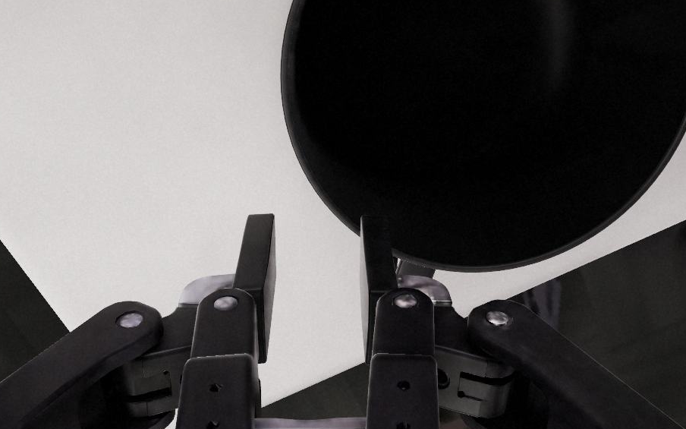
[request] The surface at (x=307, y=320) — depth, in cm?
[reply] Estimated at 32 centimeters.
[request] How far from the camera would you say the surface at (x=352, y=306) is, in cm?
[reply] Approximately 32 centimeters.
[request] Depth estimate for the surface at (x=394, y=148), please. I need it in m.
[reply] Approximately 0.29 meters.
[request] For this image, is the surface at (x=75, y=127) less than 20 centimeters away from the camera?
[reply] No.
